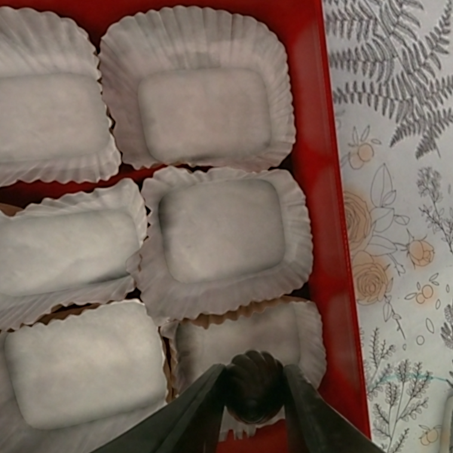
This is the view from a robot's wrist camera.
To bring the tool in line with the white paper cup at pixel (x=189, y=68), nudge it left.
